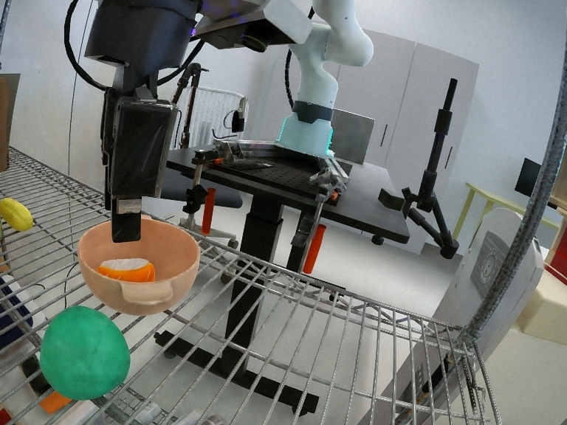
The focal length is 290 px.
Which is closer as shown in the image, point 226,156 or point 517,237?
point 517,237

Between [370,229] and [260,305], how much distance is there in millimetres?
406

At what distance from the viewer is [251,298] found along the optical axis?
2.471ft

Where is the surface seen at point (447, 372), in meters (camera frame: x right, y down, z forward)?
(0.225, 0.219, 0.316)

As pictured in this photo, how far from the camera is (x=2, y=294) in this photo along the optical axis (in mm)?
187

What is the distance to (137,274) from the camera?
0.249 m

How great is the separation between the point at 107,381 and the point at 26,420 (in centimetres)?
55.9

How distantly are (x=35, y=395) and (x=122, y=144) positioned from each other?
61.4 centimetres

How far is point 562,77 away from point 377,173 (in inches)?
39.35

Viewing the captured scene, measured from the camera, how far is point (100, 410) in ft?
0.457

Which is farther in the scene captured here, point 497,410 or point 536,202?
point 536,202

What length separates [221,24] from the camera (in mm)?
194

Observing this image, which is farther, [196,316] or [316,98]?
[316,98]

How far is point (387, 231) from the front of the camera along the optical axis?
0.515 metres

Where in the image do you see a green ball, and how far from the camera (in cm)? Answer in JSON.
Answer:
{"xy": [73, 356], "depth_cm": 12.7}

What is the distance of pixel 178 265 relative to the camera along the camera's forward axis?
0.301 meters

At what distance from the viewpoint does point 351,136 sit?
124.3 cm

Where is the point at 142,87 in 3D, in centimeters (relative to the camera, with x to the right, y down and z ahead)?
(-8.3, -7.4, 14.8)

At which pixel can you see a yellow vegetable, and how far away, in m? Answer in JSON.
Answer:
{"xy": [22, 223], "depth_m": 0.271}
